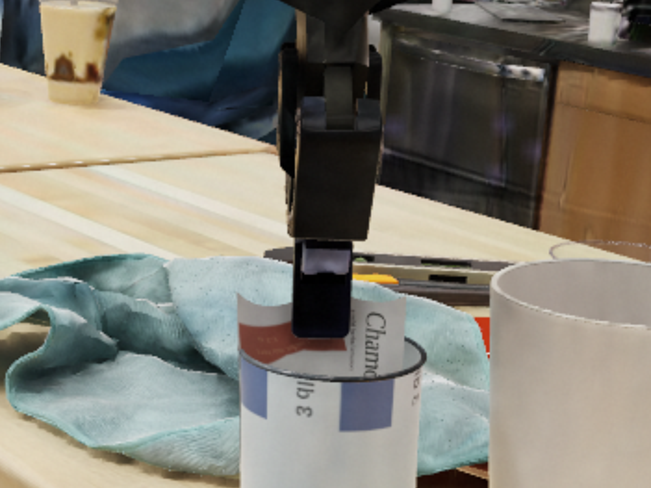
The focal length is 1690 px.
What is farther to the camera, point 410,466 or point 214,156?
point 214,156

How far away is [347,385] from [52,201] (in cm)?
74.3

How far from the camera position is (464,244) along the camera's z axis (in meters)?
1.242

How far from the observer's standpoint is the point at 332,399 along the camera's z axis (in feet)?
1.953

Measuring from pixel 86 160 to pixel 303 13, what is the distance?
0.918m

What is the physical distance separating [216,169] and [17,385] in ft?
2.145

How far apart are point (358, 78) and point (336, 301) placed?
9.2 centimetres

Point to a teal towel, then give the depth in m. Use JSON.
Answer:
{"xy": [112, 349], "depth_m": 0.899}

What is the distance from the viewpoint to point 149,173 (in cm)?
143.2

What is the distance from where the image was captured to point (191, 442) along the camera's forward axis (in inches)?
29.57

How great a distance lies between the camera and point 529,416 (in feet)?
2.049

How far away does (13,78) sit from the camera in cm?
193.9

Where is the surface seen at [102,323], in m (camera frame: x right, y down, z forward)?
(-0.121, 0.044, 0.914)

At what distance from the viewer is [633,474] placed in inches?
24.16

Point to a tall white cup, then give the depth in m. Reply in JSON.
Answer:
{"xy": [614, 477], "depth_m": 0.614}

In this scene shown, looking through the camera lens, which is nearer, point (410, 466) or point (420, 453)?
point (410, 466)

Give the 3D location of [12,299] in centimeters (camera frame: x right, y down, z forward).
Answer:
(-16.1, 2.9, 86.1)

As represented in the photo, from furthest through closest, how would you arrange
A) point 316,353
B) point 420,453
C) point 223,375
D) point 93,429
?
point 223,375 → point 93,429 → point 420,453 → point 316,353

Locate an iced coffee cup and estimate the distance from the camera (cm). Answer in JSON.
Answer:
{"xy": [78, 69], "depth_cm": 175.9}

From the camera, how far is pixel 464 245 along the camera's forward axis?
123.6cm
